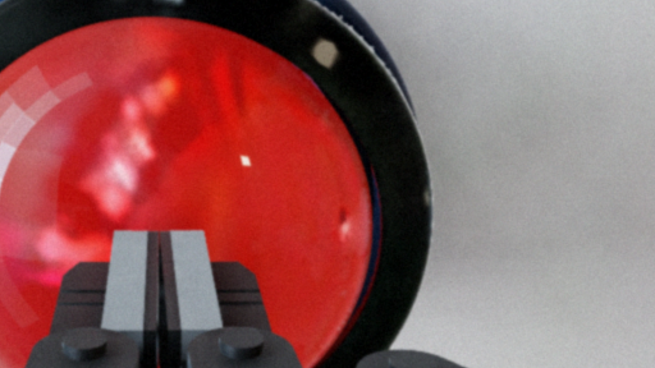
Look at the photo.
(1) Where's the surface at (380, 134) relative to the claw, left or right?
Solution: Right
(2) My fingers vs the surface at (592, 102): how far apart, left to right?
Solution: 12.3 cm to the right
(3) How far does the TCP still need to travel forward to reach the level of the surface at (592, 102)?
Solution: 14.0 cm
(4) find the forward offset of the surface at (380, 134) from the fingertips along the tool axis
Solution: 3.5 cm
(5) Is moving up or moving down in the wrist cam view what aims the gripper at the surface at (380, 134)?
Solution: Up
